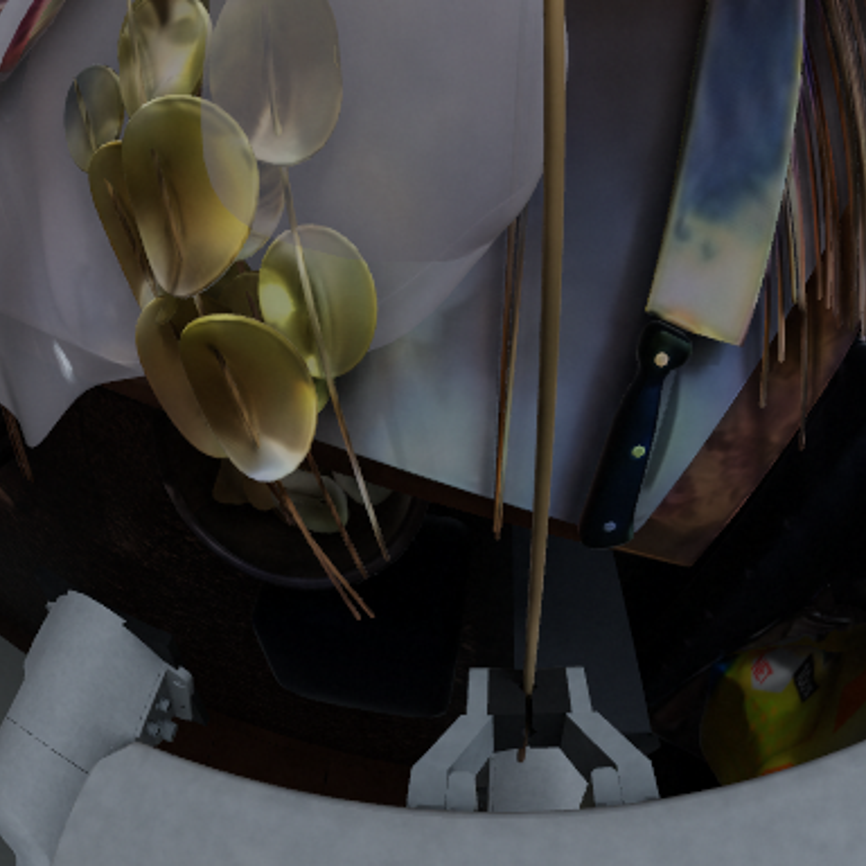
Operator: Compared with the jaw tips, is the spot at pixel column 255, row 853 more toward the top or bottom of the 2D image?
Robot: bottom
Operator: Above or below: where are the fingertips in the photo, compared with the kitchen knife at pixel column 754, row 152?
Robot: below
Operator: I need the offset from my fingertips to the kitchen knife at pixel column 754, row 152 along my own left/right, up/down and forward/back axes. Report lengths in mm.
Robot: right 82 mm / up 153 mm / forward 68 mm
